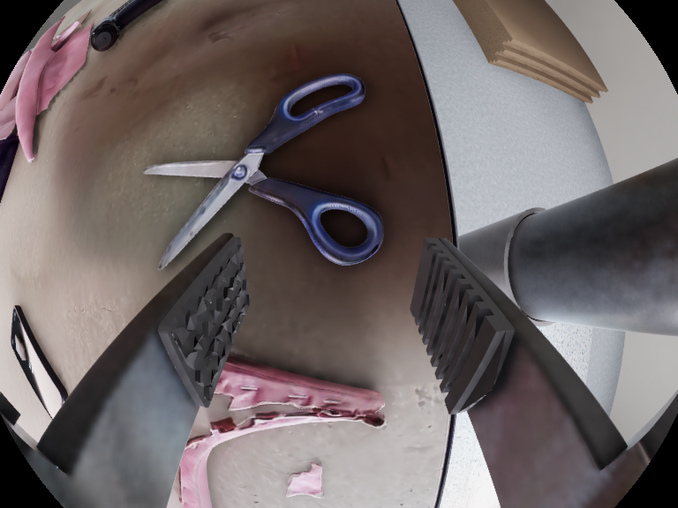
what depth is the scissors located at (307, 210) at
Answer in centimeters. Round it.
That's 16 cm.
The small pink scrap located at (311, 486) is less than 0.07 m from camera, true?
No.
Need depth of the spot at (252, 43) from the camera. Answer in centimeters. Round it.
About 19 cm from the camera.
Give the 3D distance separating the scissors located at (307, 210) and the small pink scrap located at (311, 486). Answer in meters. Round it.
Roughly 0.22 m in a straight line.
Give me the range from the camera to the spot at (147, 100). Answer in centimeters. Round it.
Close to 18 cm.
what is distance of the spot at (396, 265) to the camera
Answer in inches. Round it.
Its depth is about 7 in.
